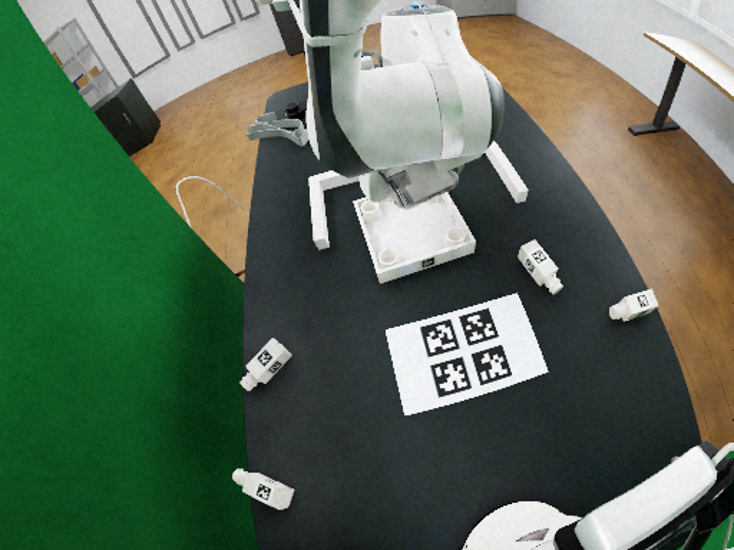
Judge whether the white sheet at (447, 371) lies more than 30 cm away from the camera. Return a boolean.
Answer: True
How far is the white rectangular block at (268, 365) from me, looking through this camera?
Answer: Approx. 45.0 cm.
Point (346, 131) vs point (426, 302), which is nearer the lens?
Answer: Point (346, 131).
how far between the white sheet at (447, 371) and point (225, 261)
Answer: Approx. 147.2 cm.
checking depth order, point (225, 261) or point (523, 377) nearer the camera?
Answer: Point (523, 377).
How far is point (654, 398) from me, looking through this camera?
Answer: Approx. 32.7 cm.
